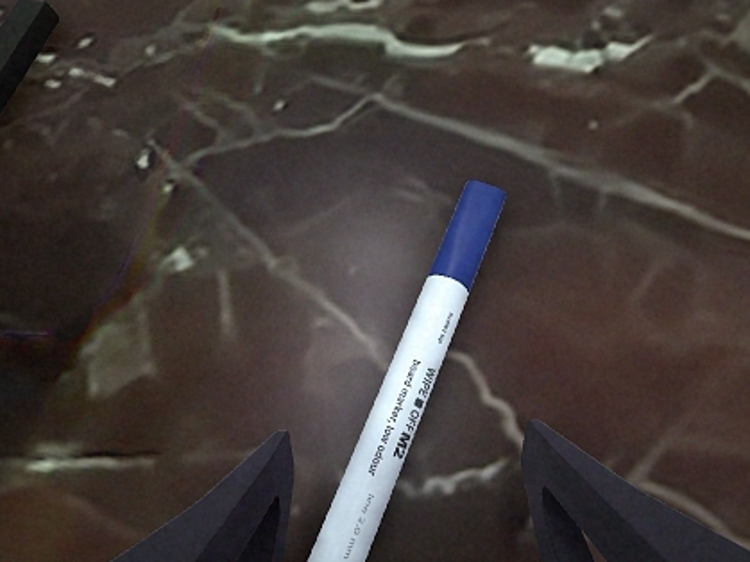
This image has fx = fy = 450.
**How do the blue marker cap and the black whiteboard stand compare, which is closer to the camera?
A. the blue marker cap
B. the black whiteboard stand**
A

**Tell me if the blue marker cap is wider than 0.03 meters.
A. No
B. Yes**
A

**How much is the distance from the blue marker cap near (455, 247) to the black whiteboard stand near (8, 65)?
A. 0.207 meters
B. 0.443 meters**
A

